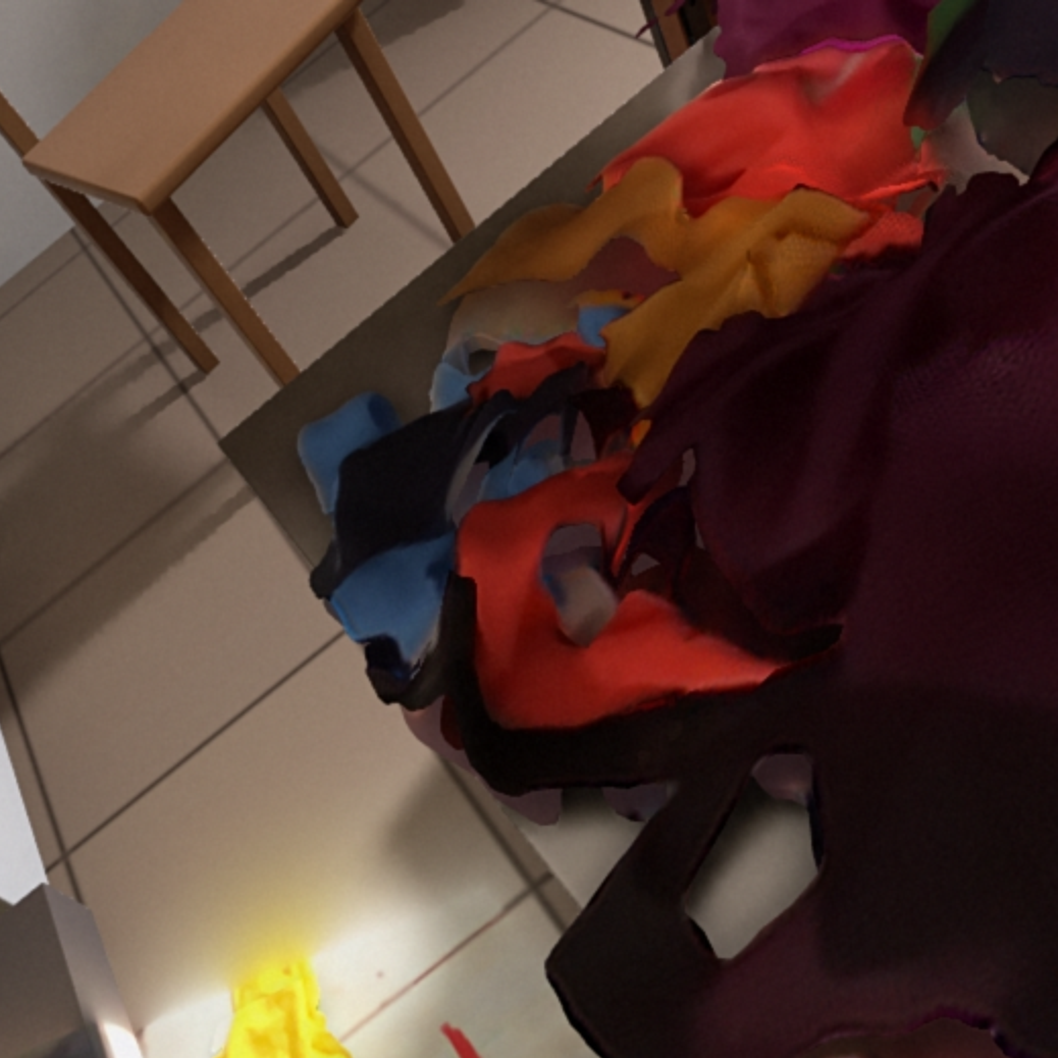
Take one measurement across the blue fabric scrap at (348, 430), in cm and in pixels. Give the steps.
Actual size ≈ 3.7 cm
Edge pixels: (310, 478), (379, 393)
Apparent size = √((379 - 310)² + (478 - 393)²) = 109 px
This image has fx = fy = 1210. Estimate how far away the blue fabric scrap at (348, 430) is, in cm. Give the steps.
Distance from the camera = focal length × actual size / apparent size = 1210 × 3.7 / 109 = 41.1 cm
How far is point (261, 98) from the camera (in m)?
1.531
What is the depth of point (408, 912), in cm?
130.1
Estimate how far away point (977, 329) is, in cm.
27.6
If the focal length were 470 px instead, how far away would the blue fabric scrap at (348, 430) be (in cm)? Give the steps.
Distance from the camera = focal length × actual size / apparent size = 470 × 3.7 / 109 = 16.0 cm
